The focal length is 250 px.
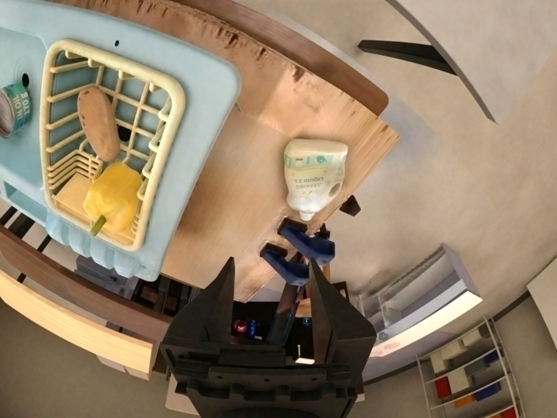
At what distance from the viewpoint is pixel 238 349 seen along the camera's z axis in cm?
9.7

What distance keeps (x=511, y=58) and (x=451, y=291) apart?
1.384 metres

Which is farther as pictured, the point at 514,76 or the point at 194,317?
the point at 514,76

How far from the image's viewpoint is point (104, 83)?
0.172 metres

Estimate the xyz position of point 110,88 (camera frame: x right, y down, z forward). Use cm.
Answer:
(-15.8, -11.4, 17.6)

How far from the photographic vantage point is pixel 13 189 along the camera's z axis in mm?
200

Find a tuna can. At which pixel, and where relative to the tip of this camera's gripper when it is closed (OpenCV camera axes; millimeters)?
[19,109], offset (-292, -154, -24)

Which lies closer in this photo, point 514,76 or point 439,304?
point 514,76

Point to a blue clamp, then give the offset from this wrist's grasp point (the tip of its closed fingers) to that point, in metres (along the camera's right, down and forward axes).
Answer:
(290, 275), offset (0.021, 0.047, 0.140)

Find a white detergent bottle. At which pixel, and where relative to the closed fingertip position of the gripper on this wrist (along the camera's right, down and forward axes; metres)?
[319, 168], offset (0.044, -0.079, 0.057)

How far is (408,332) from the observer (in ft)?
4.255

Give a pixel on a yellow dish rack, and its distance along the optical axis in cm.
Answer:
(70, 200), 19.4 cm

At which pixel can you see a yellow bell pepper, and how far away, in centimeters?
(116, 182), 18.2 centimeters

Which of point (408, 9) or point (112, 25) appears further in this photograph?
point (408, 9)

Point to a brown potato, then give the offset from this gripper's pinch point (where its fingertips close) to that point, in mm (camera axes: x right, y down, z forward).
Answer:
(91, 110), offset (-151, -122, -24)

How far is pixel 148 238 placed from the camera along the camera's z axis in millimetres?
222

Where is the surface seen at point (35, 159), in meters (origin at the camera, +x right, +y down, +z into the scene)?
(-0.305, -0.062, 0.198)

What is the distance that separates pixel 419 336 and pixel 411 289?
0.360 m

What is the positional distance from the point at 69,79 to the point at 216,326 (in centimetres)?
22.6

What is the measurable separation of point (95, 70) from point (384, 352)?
2077 mm

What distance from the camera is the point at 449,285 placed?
4.580 ft

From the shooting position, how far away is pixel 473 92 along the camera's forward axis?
8.57 inches

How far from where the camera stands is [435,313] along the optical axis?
3.819 feet
